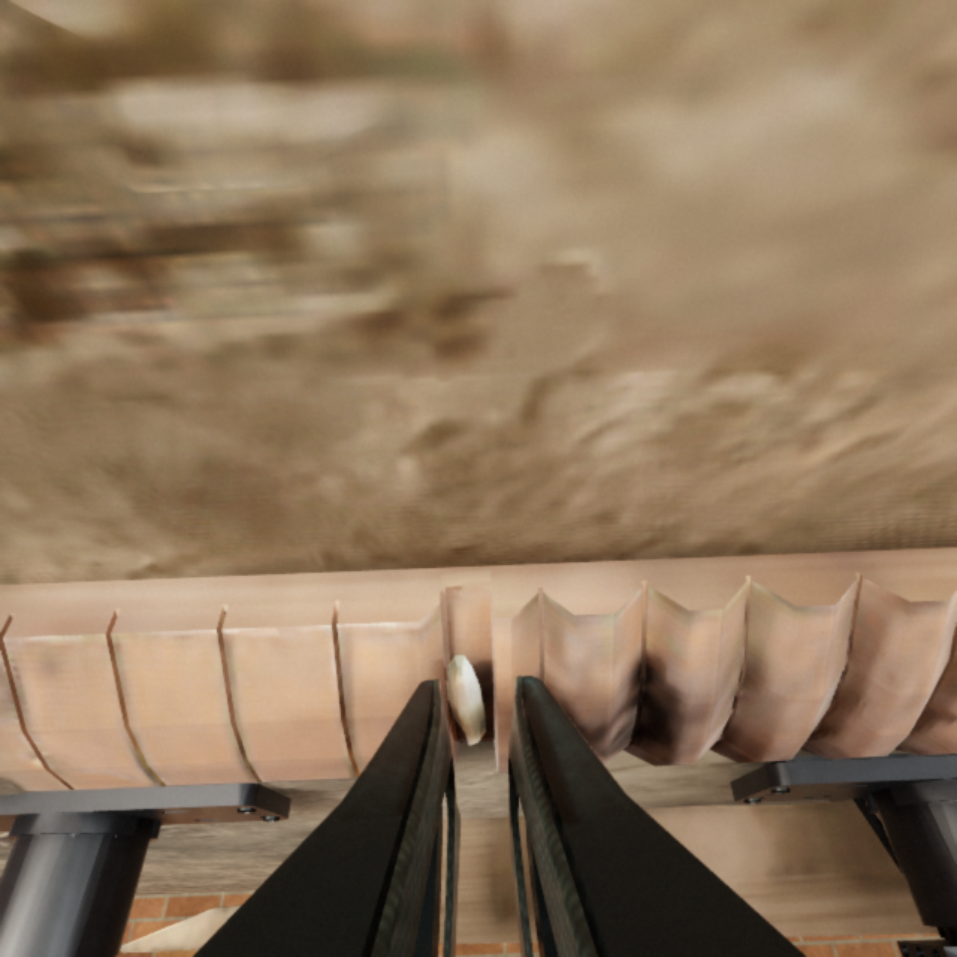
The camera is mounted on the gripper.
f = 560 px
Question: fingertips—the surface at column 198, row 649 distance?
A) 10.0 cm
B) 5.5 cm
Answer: B) 5.5 cm

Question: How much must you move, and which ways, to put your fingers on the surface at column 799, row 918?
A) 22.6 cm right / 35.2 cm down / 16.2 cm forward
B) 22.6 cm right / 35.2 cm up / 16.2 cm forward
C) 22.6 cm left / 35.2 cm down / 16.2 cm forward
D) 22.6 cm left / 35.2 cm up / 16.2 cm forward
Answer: A) 22.6 cm right / 35.2 cm down / 16.2 cm forward

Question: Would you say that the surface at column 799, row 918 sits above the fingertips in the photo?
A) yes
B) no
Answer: B) no

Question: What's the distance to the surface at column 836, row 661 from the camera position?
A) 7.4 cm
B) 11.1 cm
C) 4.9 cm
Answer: B) 11.1 cm

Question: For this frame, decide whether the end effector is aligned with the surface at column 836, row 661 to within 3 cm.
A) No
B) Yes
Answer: A) No

